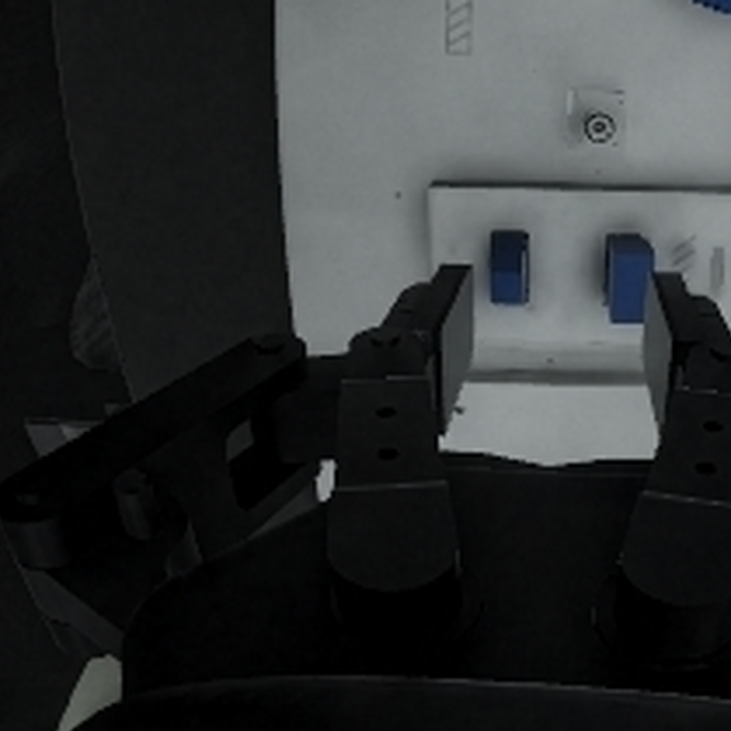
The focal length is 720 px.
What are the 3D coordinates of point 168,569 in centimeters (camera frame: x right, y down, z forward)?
(-2.5, 2.6, 8.7)

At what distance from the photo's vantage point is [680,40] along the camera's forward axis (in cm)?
17.8

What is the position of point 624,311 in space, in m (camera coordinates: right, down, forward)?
(0.073, -0.014, 0.195)

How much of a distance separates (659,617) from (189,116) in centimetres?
22.6

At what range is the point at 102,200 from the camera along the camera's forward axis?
26.1 centimetres

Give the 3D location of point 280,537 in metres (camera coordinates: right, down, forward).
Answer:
(-0.010, 0.019, 0.080)

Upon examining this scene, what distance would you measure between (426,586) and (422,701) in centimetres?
3.0

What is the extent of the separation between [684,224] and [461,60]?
0.274ft

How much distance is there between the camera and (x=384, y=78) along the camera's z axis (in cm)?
20.6

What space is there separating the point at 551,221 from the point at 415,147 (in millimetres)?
48

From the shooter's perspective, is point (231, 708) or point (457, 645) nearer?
point (231, 708)

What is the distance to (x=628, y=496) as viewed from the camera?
0.081 m

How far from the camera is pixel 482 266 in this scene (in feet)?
0.711

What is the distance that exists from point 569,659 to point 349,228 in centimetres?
18.6

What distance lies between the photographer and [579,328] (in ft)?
0.716

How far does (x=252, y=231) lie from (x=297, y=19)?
0.247 ft

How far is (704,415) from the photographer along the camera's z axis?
3.25 inches

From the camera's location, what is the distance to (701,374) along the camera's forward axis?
0.101 meters

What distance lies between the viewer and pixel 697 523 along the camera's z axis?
6.3 centimetres
